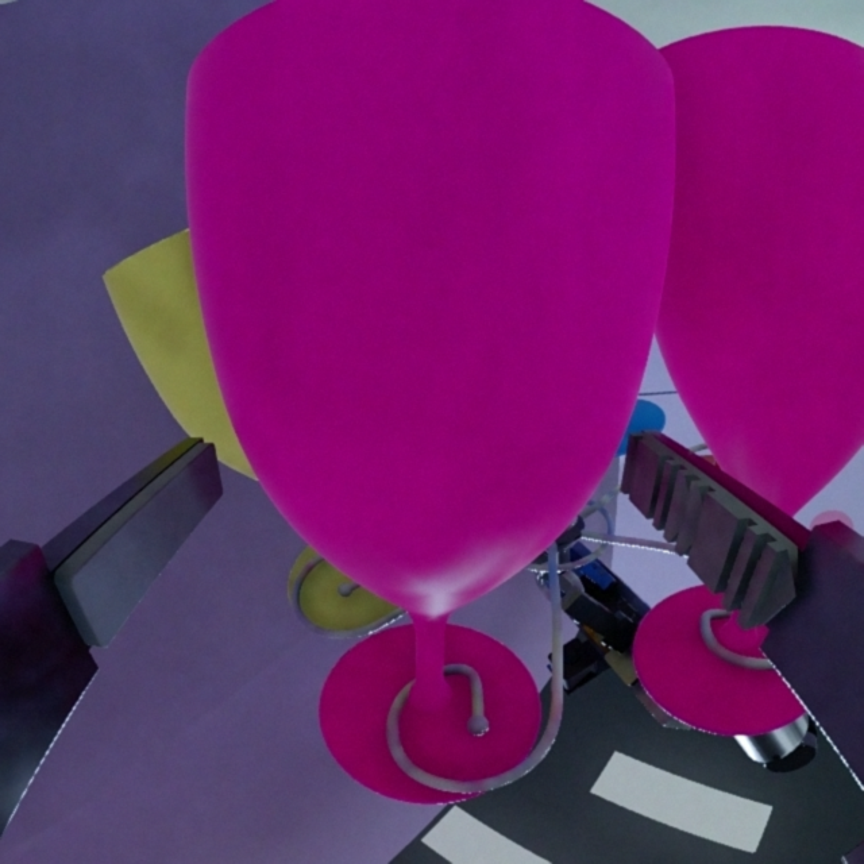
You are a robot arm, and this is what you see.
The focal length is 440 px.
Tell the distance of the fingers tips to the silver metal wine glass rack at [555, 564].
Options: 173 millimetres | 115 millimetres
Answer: 115 millimetres
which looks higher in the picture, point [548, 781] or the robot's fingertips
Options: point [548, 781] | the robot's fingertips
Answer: the robot's fingertips
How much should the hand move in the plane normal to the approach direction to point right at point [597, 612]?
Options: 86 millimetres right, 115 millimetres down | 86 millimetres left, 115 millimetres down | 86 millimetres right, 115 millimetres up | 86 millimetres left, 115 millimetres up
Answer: 86 millimetres right, 115 millimetres down
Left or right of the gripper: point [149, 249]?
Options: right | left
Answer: left
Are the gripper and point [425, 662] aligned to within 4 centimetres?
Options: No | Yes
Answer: No
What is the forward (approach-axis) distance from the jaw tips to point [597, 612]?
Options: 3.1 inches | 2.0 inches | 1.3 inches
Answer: 3.1 inches
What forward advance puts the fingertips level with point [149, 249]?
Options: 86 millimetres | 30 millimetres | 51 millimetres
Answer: 30 millimetres
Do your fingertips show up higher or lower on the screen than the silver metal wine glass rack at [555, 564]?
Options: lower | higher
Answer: higher
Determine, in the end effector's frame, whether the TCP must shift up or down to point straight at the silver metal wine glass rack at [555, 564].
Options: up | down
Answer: down
